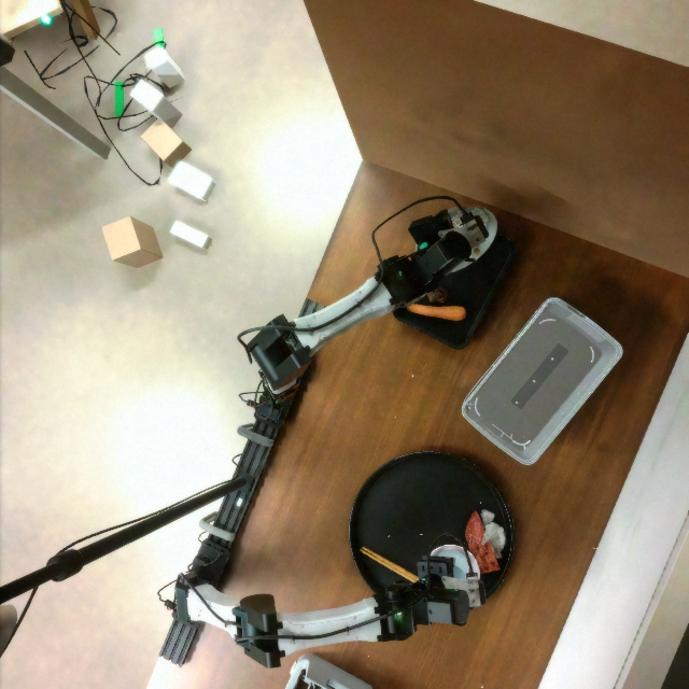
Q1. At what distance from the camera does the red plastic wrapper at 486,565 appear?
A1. 1.42 metres

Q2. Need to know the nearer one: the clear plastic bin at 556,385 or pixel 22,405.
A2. the clear plastic bin at 556,385

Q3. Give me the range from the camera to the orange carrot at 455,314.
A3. 1.45 metres

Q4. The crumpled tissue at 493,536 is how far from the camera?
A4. 1.42 metres

